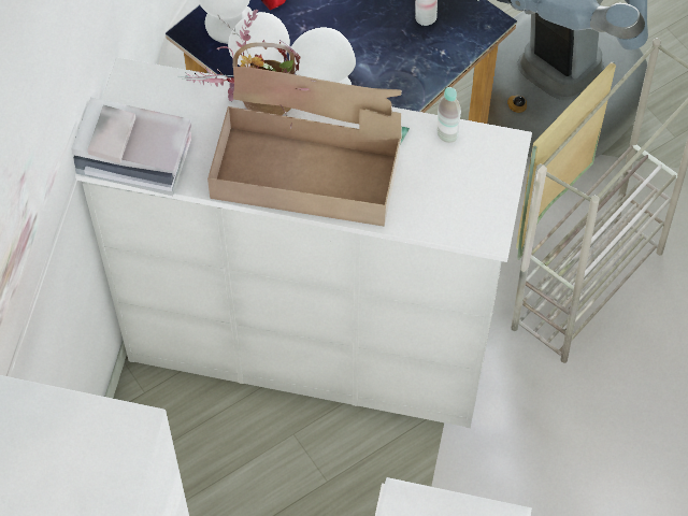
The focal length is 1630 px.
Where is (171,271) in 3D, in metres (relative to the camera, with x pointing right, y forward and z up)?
(-0.512, 4.831, -0.040)

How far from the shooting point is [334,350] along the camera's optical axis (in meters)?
5.065

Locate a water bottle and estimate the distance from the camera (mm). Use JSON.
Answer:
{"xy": [444, 124], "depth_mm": 4431}

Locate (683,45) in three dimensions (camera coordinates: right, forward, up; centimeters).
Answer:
(126.7, 611.3, 79.3)

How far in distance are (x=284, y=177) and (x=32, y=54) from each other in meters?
0.860

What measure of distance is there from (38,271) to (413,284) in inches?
41.21

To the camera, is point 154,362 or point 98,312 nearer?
point 98,312

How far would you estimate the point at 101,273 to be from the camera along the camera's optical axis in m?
4.974

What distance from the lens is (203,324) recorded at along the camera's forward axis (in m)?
5.096

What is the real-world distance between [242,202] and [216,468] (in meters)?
1.209

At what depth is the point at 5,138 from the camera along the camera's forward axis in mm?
3791

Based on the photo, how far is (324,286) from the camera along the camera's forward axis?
471.0 centimetres

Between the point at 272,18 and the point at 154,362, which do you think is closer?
the point at 272,18

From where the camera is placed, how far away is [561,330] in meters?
5.328

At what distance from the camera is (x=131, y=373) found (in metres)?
5.442

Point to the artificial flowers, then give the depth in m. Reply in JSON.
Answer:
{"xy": [232, 81], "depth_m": 4.459}

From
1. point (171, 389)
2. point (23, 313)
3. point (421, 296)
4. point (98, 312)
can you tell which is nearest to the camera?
point (23, 313)

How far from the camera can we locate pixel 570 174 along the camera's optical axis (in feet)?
16.579

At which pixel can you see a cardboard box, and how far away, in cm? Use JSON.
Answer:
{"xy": [368, 165], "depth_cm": 447.4}

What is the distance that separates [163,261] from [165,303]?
0.275 m
